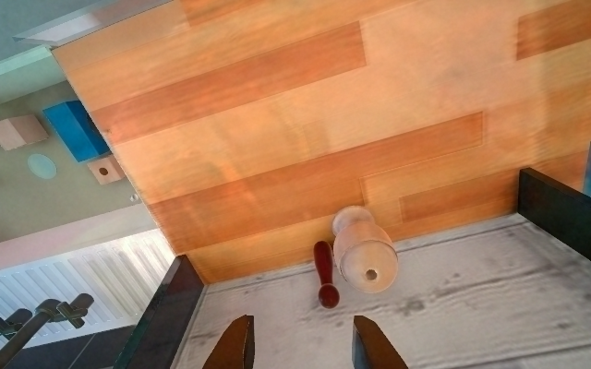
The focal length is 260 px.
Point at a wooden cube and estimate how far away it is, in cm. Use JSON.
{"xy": [23, 135], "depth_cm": 28.3}
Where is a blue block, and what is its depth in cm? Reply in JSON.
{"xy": [79, 136], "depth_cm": 28.0}
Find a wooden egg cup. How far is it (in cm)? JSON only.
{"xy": [363, 227], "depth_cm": 20.4}
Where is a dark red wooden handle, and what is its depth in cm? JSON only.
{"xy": [326, 296], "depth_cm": 19.9}
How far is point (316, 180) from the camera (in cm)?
23.3
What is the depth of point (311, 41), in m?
0.188
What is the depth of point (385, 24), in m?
0.184
